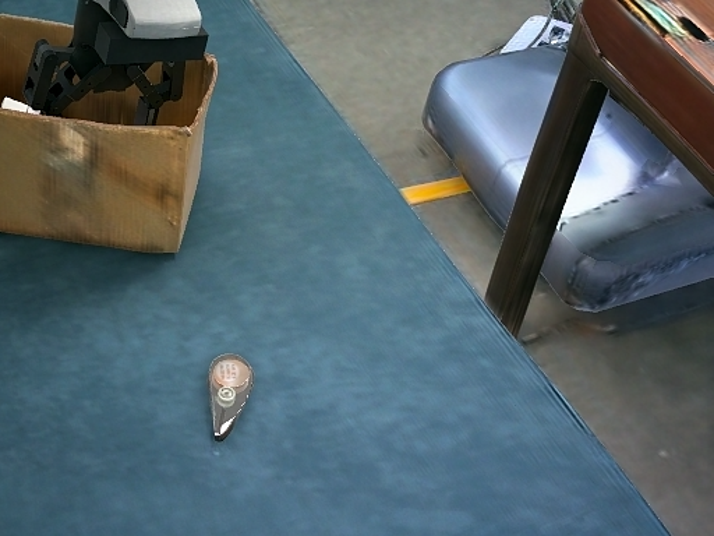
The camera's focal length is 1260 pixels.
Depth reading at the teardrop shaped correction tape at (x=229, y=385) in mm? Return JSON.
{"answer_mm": 1103}

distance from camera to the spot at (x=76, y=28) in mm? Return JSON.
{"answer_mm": 1098}

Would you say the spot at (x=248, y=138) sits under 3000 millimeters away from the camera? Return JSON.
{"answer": true}

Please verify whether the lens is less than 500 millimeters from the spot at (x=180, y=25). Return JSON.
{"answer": false}

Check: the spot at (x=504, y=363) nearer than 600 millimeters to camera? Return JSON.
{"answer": false}

